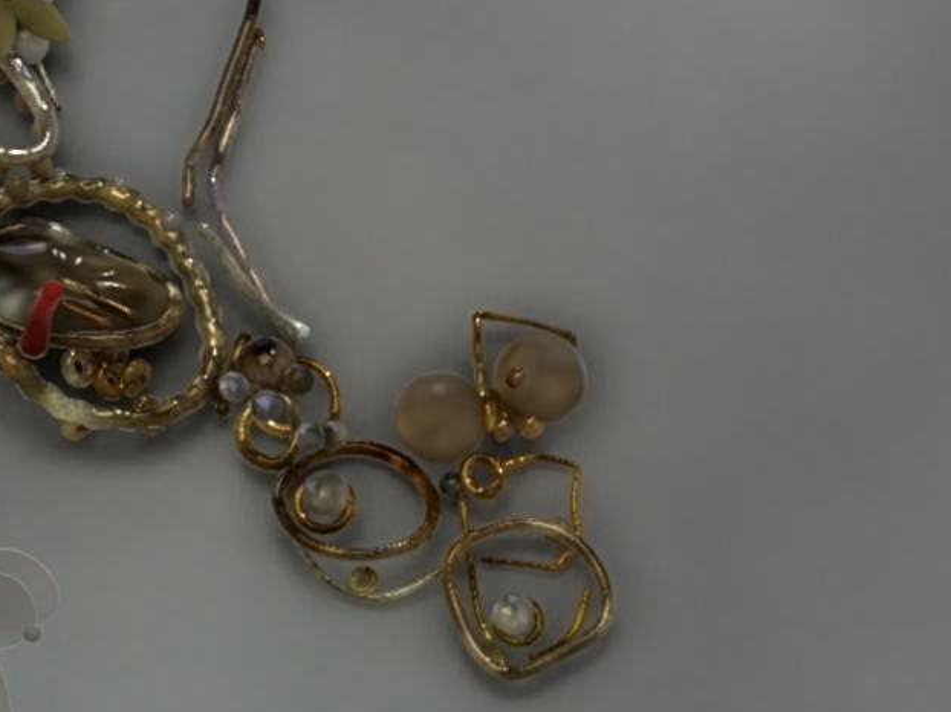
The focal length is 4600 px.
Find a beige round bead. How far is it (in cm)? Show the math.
Pixel: (540, 388)
Edge pixels: (473, 375), (586, 375)
Size in the image = 586 - 473 = 113 px
Physical size ≈ 1.3 cm
Distance from the camera = focal length · physical size / size in the image = 4600 · 1.3 / 113 = 52.9 cm
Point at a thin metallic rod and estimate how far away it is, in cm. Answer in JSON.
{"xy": [233, 112], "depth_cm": 56.8}
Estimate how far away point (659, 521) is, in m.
0.552
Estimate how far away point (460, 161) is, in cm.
56.9
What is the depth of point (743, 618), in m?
0.548
